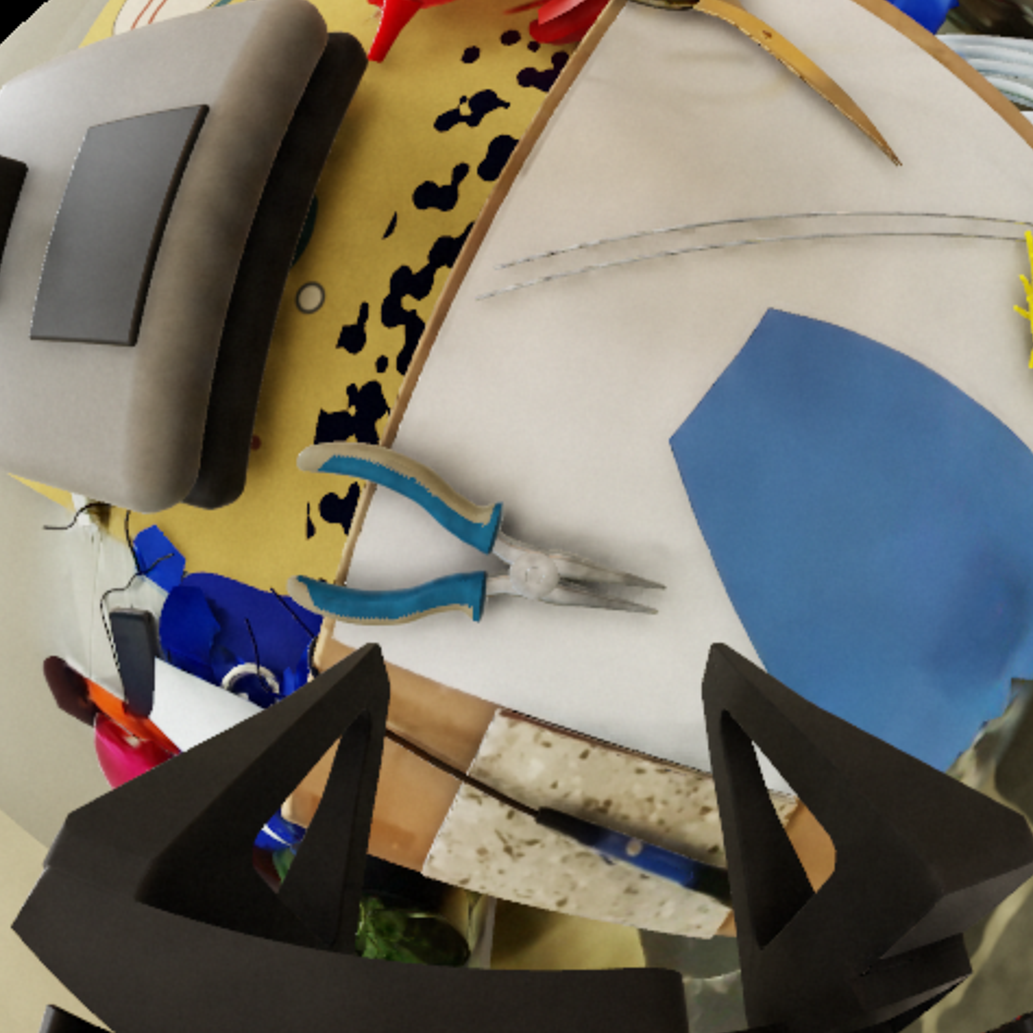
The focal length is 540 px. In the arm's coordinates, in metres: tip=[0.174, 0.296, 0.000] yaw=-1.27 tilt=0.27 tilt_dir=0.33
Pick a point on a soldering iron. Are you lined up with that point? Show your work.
Soldering iron: at (596, 835)
Spot straight below the gripper: (549, 556)
Gap right in the picture ≈ 0.022 m
Gap up in the picture ≈ -0.136 m
Picture right, in the arm's axes = (cos(yaw), sin(yaw)) = (cos(-1.27), sin(-1.27)) = (0.296, -0.955)
Picture up, in the arm's axes = (-sin(yaw), cos(yaw)) = (0.955, 0.296)
Move = gap right · picture right + gap up · picture up = 0.022 · (0.296, -0.955) + (-0.136) · (0.955, 0.296) = (-0.123, -0.061) m
Target = tip + move = (0.174, 0.296) + (-0.123, -0.061) = (0.051, 0.235) m
Length of the move = √((-0.123)² + (-0.061)²) = 0.137 m
Lined up (within 0.02 m)? 0.137 ≥ 0.02, so no
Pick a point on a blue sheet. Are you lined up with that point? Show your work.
Blue sheet: at (927, 609)
Spot straight below the gripper: (549, 556)
Gap right in the picture ≈ 0.185 m
Gap up in the picture ≈ -0.025 m
Picture right, in the arm's axes = (cos(yaw), sin(yaw)) = (cos(-1.27), sin(-1.27)) = (0.296, -0.955)
Picture up, in the arm's axes = (-sin(yaw), cos(yaw)) = (0.955, 0.296)
Move = gap right · picture right + gap up · picture up = 0.185 · (0.296, -0.955) + (-0.025) · (0.955, 0.296) = (0.031, -0.184) m
Target = tip + move = (0.174, 0.296) + (0.031, -0.184) = (0.205, 0.112) m
Length of the move = √(0.031² + (-0.184)²) = 0.187 m
Lined up (within 0.02 m)? 0.187 ≥ 0.02, so no
